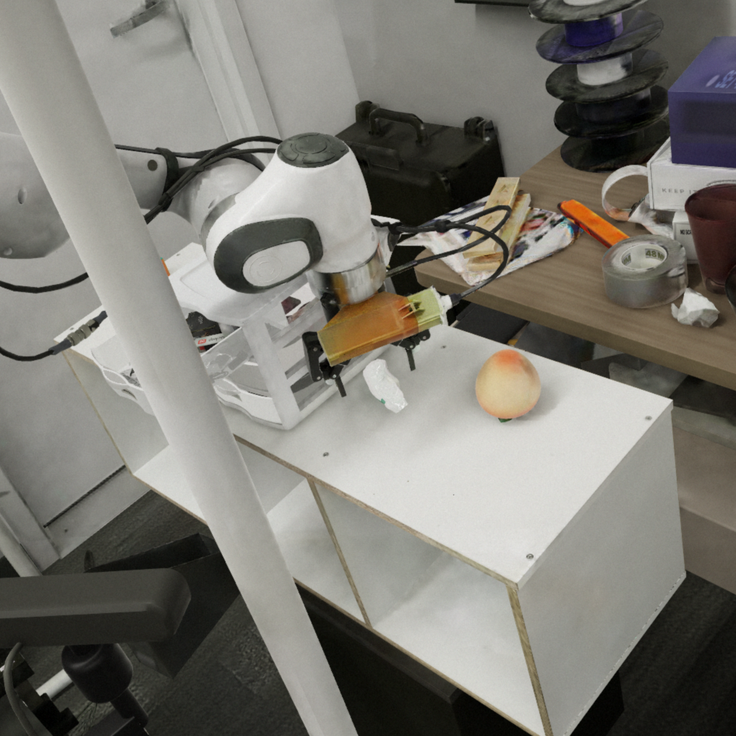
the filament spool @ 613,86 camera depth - 1.6 m
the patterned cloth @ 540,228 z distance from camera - 1.5 m
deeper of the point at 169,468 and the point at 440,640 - the point at 169,468
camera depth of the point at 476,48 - 2.1 m
